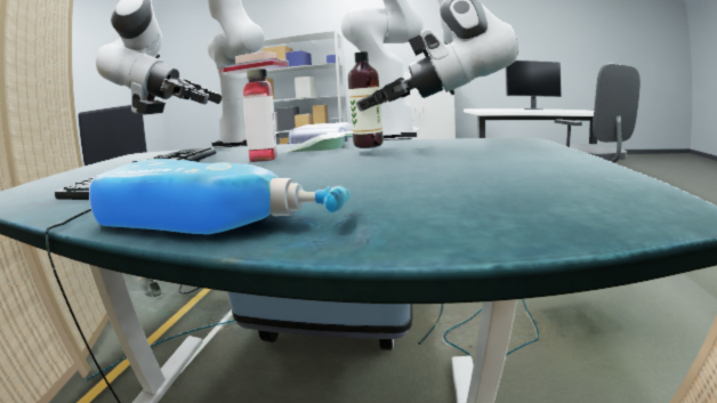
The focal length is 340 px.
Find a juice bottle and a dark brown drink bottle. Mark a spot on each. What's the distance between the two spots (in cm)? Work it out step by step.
Juice bottle: at (257, 110), depth ≈ 65.8 cm
Dark brown drink bottle: at (363, 135), depth ≈ 67.6 cm
Offset across the image ≈ 22.3 cm
Depth offset = 67.6 - 65.8 = 1.8 cm
Distance = sqrt(offset across the image^2 + depth offset^2) = sqrt(22.3^2 + 1.8^2) = 22.4 cm
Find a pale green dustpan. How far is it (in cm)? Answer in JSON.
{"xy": [333, 140], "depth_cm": 78.6}
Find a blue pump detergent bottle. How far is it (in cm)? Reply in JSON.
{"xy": [222, 208], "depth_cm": 27.0}
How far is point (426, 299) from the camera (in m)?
0.218
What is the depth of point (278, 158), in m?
0.715
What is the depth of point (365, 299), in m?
0.224
